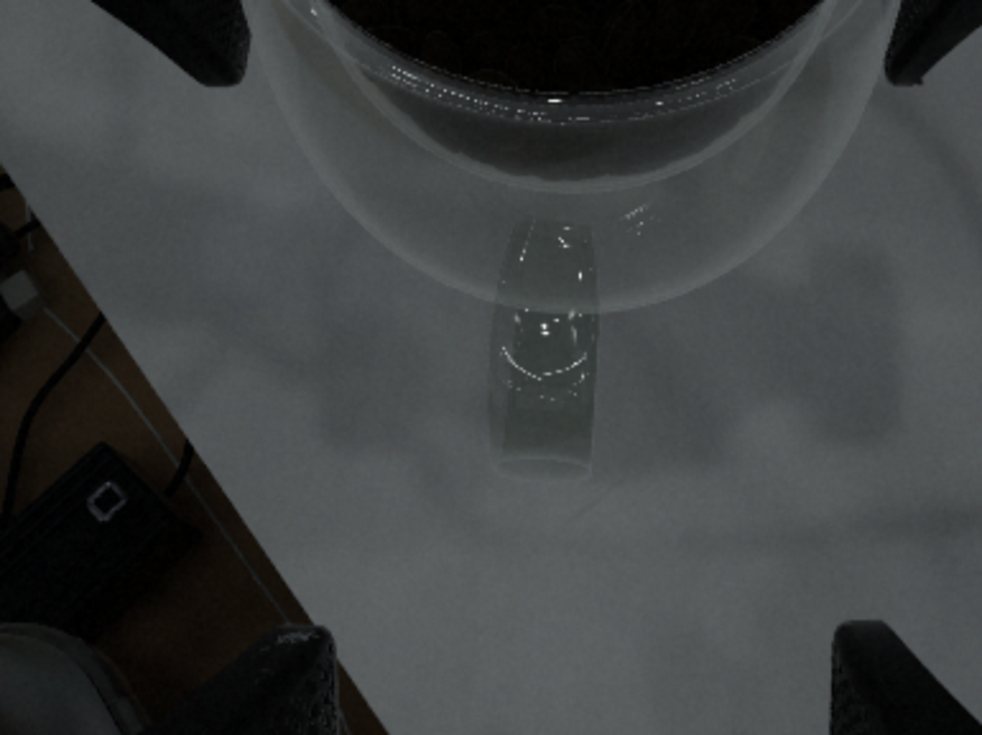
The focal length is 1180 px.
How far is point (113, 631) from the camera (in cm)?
102.3
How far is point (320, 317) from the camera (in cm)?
34.4
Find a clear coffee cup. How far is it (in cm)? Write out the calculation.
Position in the image: (651, 225)
Edges: (275, 96), (871, 93)
Apparent size = sqrt((871 - 275)**2 + (96 - 93)**2) = 596 px
Physical size ~ 7.9 cm
Depth = focal length * physical size / apparent size = 1180 * 7.9 / 596 = 15.6 cm
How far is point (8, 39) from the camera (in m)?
0.384
